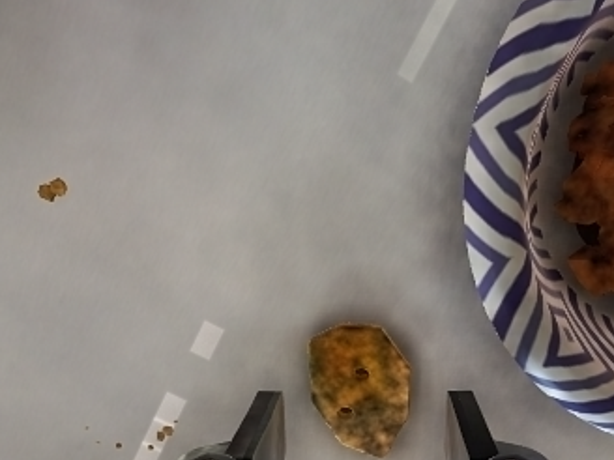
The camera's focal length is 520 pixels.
What's the camera's distance to the spot at pixel (219, 376)? A rough figure will do.
Answer: The z-distance from the camera to the spot at pixel (219, 376) is 17 centimeters.
More than 10 centimeters between the camera and the spot at pixel (283, 268)?
Answer: Yes.
Depth estimate for the spot at pixel (515, 40), please. A rough figure will do.
Answer: The depth at the spot at pixel (515, 40) is 11 centimeters.
How far is it from the spot at pixel (515, 40) over to the spot at pixel (210, 2)? A rough figure will do.
Answer: The estimated distance from the spot at pixel (210, 2) to the spot at pixel (515, 40) is 8 centimeters.
how far between the spot at pixel (219, 376) and the spot at pixel (92, 305)
A rough figure will do.
Answer: The vector from the spot at pixel (219, 376) to the spot at pixel (92, 305) has a length of 5 centimeters.
